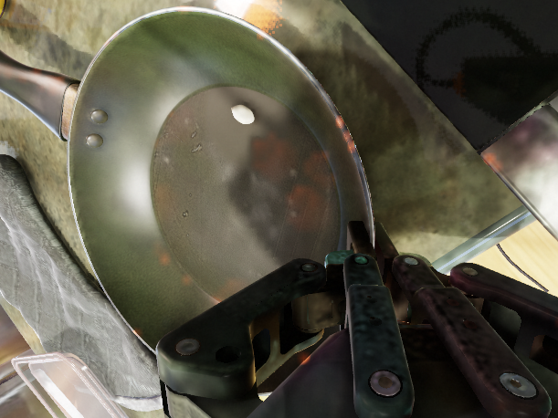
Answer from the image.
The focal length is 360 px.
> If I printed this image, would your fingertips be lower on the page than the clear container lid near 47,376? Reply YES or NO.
NO
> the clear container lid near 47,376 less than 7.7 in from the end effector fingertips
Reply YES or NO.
NO
